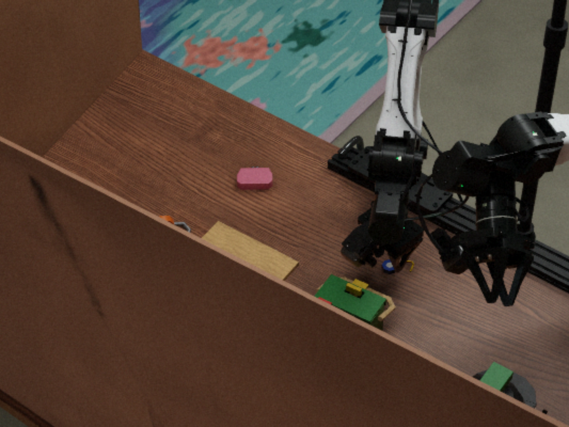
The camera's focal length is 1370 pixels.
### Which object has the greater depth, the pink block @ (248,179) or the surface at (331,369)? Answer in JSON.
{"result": "pink block @ (248,179)"}

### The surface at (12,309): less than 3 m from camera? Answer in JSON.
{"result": true}

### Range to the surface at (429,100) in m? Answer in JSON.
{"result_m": 3.86}

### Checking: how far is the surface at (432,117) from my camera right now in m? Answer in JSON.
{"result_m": 3.81}

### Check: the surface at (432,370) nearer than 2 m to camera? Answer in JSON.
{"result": true}

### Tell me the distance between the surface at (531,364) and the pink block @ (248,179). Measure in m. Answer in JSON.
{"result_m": 0.65}

